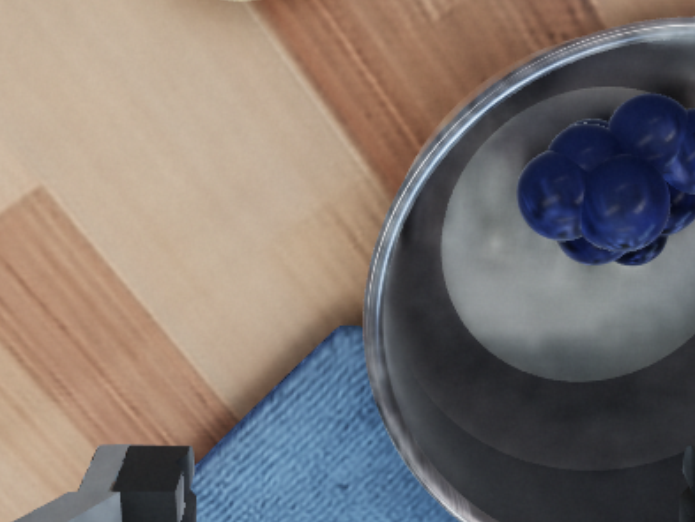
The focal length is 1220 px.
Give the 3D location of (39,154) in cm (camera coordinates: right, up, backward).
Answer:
(-6.5, 2.3, -26.0)

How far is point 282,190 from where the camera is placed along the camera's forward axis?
26.8cm

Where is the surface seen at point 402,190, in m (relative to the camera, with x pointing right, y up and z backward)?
(0.010, 0.013, -0.221)

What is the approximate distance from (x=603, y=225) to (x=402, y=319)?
0.175 ft

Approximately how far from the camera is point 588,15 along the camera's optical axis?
261mm

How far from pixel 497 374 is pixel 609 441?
0.031 m

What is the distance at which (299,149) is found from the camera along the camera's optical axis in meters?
0.265

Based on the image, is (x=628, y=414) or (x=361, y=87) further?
(x=628, y=414)

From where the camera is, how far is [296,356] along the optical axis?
282 millimetres

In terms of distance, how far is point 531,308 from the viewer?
0.928ft

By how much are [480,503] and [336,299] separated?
5.7cm

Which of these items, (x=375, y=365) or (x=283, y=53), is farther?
(x=283, y=53)

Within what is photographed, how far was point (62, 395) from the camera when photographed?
280 mm

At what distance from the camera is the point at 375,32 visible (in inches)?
10.16

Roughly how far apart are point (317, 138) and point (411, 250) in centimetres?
3.3

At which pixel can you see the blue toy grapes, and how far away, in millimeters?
(664, 170), 247 millimeters

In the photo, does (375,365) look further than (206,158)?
No

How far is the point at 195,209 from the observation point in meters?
0.268
